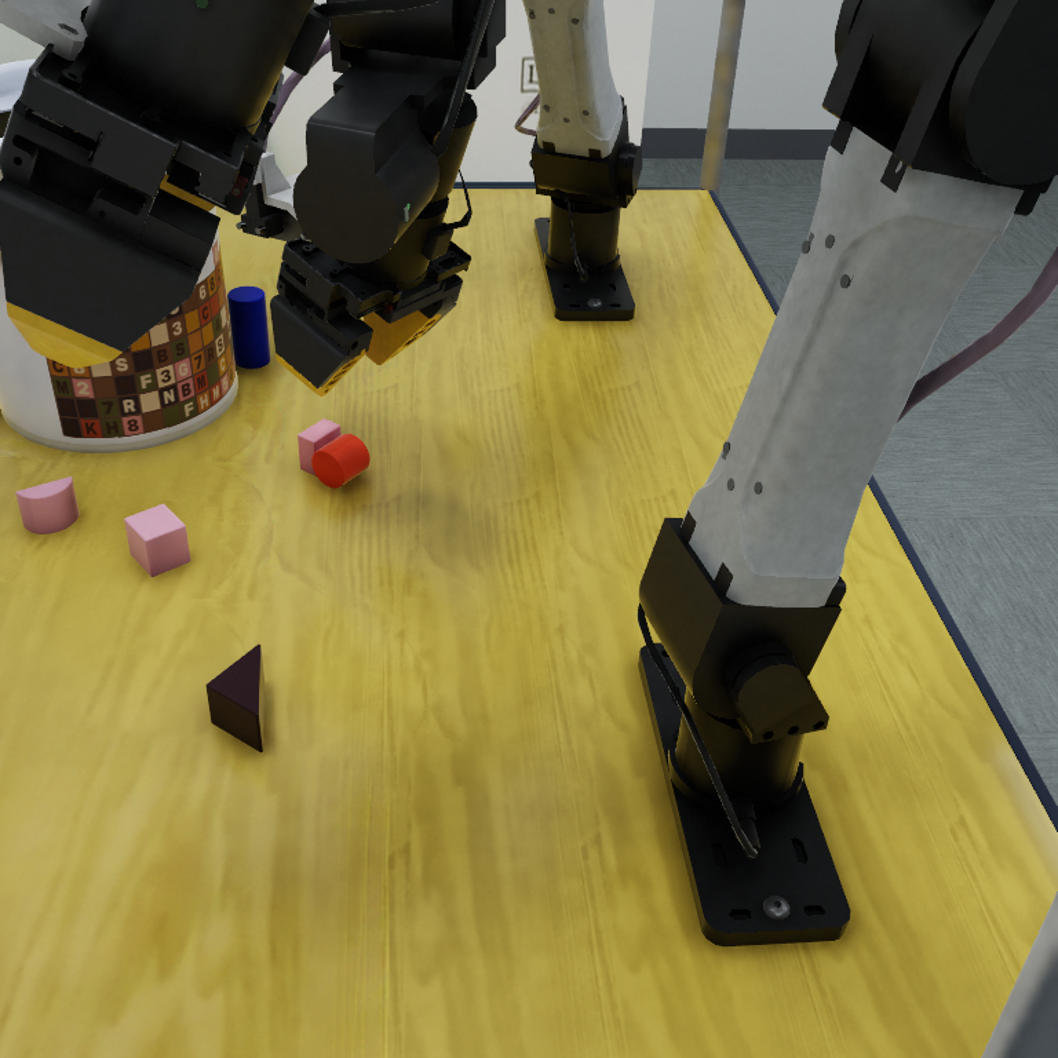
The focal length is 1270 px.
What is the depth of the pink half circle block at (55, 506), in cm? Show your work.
Actual size ≈ 3.5 cm
Endpoints: (20, 515), (76, 501)
Size in the image = √((76 − 20)² + (515 − 501)²) = 58 px
Distance from the camera = focal length × actual size ÷ size in the image = 1270 × 3.5 ÷ 58 = 76.6 cm
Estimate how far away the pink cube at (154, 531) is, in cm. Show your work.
Actual size ≈ 4.0 cm
Endpoints: (146, 509), (169, 570)
Size in the image = √((169 − 146)² + (570 − 509)²) = 65 px
Distance from the camera = focal length × actual size ÷ size in the image = 1270 × 4.0 ÷ 65 = 78.2 cm
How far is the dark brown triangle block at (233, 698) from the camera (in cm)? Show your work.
Actual size ≈ 2.9 cm
Endpoints: (208, 698), (264, 698)
Size in the image = 264 − 208 = 56 px
Distance from the camera = focal length × actual size ÷ size in the image = 1270 × 2.9 ÷ 56 = 65.8 cm
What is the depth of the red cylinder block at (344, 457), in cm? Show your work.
Actual size ≈ 3.9 cm
Endpoints: (317, 476), (364, 444)
Size in the image = √((364 − 317)² + (476 − 444)²) = 57 px
Distance from the camera = focal length × actual size ÷ size in the image = 1270 × 3.9 ÷ 57 = 86.9 cm
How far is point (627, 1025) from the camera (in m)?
0.552
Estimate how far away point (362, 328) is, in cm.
74.2
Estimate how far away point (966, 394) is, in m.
2.507
